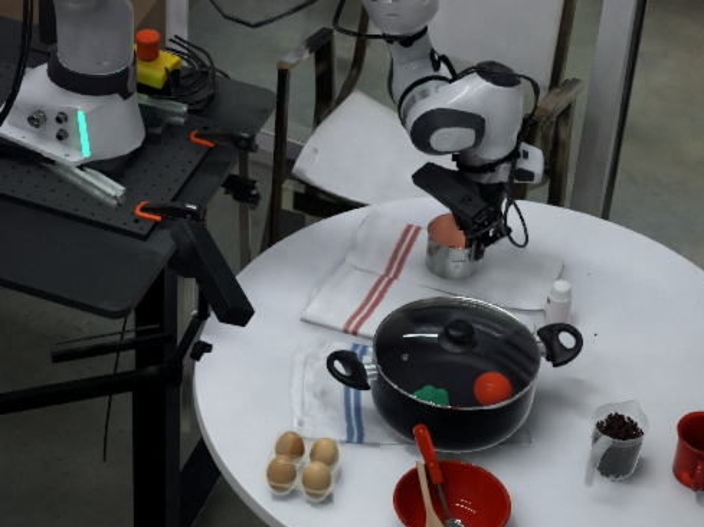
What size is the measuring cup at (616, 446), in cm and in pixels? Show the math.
Actual size ≈ 11.2 cm
Endpoints: (613, 479), (622, 401)
Apparent size = √((622 - 613)² + (479 - 401)²) = 79 px
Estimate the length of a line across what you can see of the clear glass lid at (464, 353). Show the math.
Actual size ≈ 24.2 cm
Endpoints: (373, 353), (539, 353)
Apparent size = 539 - 373 = 166 px
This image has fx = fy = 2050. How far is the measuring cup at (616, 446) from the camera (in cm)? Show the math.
Distance = focal length · actual size / apparent size = 2050 · 11.2 / 79 = 290.6 cm
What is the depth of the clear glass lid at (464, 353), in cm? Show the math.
Distance = focal length · actual size / apparent size = 2050 · 24.2 / 166 = 298.9 cm
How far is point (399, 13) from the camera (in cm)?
283.4
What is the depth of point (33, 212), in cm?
298.3
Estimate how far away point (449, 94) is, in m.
2.992
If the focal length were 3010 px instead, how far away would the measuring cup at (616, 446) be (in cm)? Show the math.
Distance = focal length · actual size / apparent size = 3010 · 11.2 / 79 = 426.7 cm
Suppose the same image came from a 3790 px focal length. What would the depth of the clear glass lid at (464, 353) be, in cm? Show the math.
Distance = focal length · actual size / apparent size = 3790 · 24.2 / 166 = 552.5 cm
